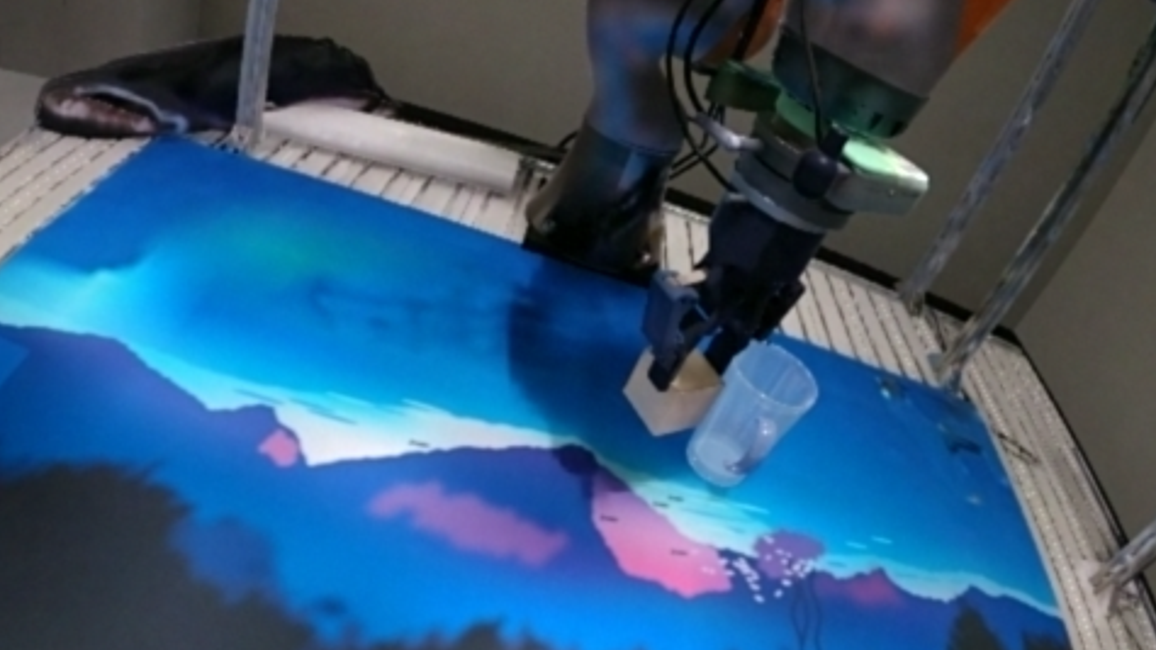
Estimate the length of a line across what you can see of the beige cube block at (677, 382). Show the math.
True size: about 6.9 cm
Edges: (638, 411), (707, 362)
Apparent size = sqrt((707 - 638)^2 + (411 - 362)^2) = 85 px
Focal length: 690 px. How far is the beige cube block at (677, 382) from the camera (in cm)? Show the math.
Depth = focal length * true size / apparent size = 690 * 6.9 / 85 = 56.0 cm
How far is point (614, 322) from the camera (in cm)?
82.5
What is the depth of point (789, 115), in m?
0.38
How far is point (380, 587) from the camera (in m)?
0.47
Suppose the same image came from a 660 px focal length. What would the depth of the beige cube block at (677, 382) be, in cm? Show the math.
Depth = focal length * true size / apparent size = 660 * 6.9 / 85 = 53.6 cm
